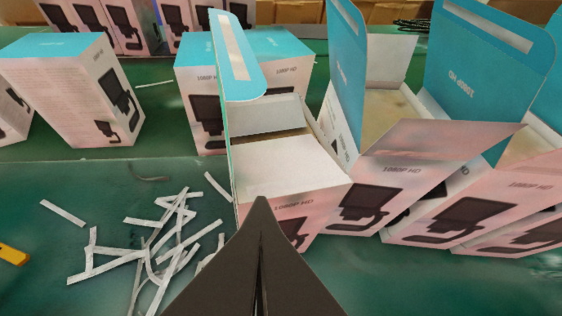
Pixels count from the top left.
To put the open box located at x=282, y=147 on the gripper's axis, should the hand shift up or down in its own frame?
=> Down.
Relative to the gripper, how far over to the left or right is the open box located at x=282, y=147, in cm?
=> Right by 2.0 cm.
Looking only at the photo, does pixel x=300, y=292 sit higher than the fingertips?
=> No.
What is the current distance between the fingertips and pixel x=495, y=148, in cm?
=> 23.8 cm.
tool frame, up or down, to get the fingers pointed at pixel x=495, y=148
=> Down.
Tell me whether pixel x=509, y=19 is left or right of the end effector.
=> Right.
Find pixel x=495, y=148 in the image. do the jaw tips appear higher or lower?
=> Lower.
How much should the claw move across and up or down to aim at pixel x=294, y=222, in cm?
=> Right by 3.8 cm, down by 11.2 cm.
